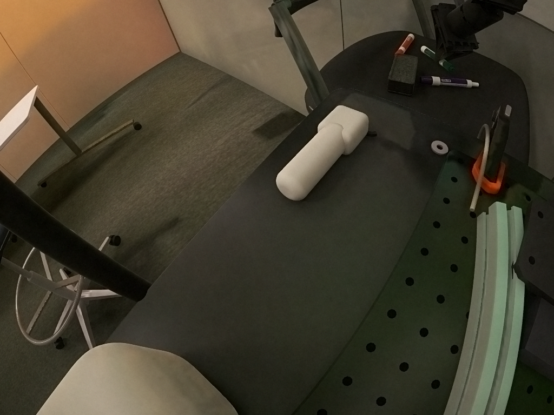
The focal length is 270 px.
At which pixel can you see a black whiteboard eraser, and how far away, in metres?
(404,64), 0.449 metres

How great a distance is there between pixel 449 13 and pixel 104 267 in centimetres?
61.0

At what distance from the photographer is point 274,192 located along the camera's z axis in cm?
23.0

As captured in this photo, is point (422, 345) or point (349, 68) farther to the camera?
point (349, 68)

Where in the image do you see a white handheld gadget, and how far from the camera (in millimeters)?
[315, 158], 207 millimeters

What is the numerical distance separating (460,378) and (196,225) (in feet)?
4.209

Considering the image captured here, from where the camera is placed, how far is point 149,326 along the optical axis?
0.183 meters

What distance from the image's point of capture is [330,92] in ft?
1.538

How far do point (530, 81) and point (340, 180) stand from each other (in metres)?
0.726

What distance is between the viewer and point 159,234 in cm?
130.6

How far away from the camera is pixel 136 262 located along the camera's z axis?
1243 millimetres

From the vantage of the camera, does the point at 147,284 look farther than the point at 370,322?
Yes

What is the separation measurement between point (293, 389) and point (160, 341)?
0.103 metres

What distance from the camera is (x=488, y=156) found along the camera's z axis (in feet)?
0.589

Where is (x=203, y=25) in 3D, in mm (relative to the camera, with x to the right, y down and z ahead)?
(-576, -1423, 1747)

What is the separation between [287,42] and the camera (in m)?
0.303

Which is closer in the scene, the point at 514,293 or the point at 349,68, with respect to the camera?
the point at 514,293

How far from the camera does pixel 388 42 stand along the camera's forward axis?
22.16 inches

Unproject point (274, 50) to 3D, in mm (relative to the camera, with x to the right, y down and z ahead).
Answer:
(-13, -868, 1338)

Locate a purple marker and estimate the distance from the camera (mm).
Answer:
(468, 84), 416 mm
